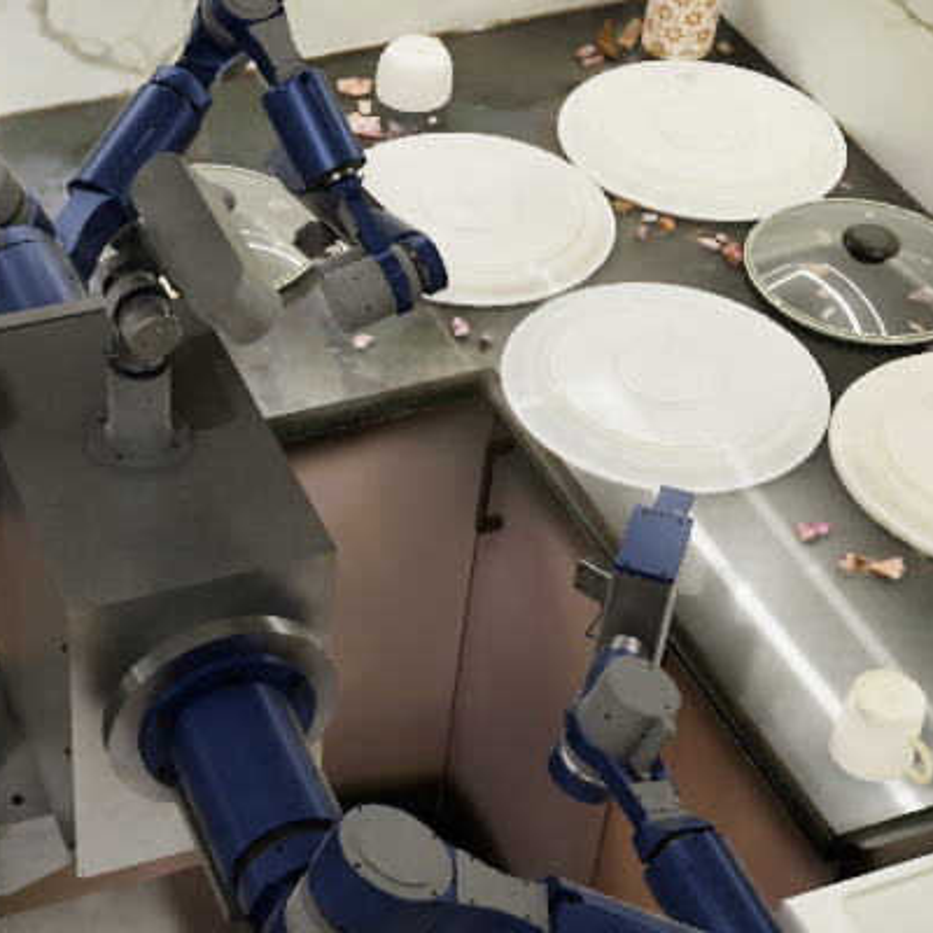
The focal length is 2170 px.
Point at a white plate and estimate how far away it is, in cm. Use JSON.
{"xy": [654, 402], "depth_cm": 201.1}
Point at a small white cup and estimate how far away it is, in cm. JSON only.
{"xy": [887, 714], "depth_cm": 166.8}
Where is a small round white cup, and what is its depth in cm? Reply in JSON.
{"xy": [421, 73], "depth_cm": 237.6}
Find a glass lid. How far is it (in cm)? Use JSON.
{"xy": [861, 253], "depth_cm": 214.3}
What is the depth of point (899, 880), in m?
1.643
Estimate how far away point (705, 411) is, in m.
2.001
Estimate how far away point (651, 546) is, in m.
1.569
